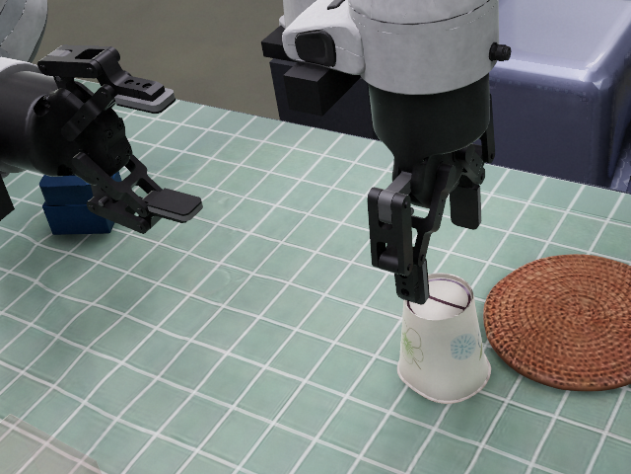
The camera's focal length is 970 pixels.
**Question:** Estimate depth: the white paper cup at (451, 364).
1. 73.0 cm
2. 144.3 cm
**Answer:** 1

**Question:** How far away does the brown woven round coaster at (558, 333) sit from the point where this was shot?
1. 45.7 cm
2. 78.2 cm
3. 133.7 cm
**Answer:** 2

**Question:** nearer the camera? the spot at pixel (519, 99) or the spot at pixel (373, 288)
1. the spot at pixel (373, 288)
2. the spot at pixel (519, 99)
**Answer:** 1

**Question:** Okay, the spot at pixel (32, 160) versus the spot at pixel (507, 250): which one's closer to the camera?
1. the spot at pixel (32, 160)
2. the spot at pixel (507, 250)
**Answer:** 1

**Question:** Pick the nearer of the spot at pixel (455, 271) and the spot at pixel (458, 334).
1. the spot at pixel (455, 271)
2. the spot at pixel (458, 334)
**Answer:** 2

